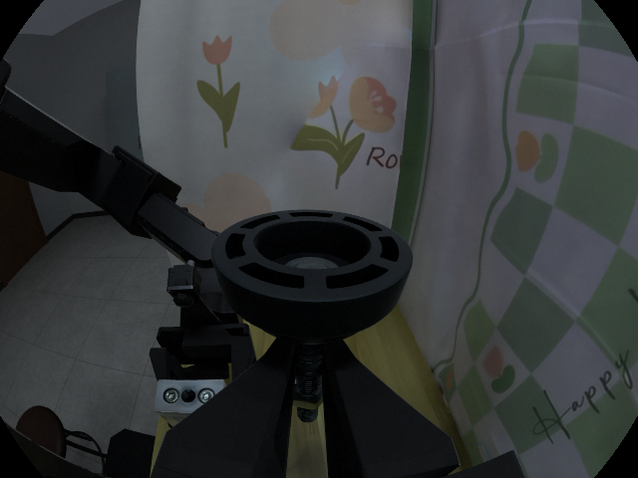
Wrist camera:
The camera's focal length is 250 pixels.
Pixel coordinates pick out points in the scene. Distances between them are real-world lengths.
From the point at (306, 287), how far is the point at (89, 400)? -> About 173.1 centimeters apart.
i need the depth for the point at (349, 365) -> Depth: 6.5 centimeters.
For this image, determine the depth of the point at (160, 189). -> Around 33.3 centimeters.
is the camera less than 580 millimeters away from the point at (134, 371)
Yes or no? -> No
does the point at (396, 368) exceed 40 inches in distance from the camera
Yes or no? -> No
